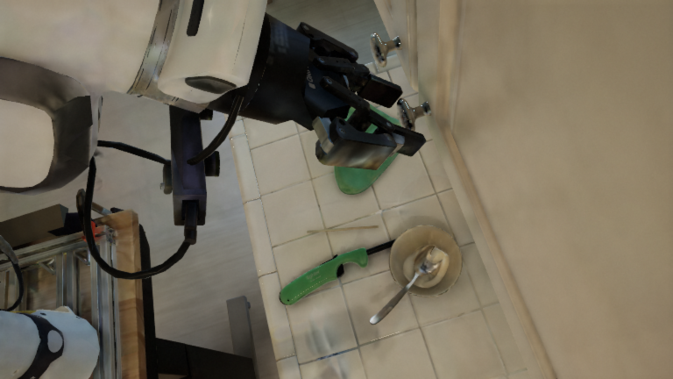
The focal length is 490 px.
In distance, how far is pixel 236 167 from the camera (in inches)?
40.78

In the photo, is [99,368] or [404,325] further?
[99,368]

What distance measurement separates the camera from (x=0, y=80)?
10.15 inches

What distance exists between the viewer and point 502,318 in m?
0.84

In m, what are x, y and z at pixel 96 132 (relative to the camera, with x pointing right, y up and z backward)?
(-0.160, 0.038, -0.326)

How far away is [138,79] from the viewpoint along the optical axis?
0.29 meters

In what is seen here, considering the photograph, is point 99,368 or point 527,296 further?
point 99,368

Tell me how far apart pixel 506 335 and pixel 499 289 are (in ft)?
1.68

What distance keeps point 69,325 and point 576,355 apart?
900mm

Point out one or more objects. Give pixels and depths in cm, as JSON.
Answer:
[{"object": "spoon", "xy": [420, 269], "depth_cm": 86.0}, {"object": "green long lighter", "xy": [311, 276], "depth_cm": 89.7}]

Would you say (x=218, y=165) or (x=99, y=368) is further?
(x=99, y=368)

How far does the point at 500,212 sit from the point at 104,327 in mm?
885

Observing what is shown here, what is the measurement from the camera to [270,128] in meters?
1.06

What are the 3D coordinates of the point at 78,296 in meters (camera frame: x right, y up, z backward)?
(-0.530, -0.219, -1.007)

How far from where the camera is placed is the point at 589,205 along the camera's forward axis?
18.0cm

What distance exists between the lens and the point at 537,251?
0.840 ft

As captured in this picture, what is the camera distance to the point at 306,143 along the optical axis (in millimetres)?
1030

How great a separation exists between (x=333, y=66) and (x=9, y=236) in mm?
1038
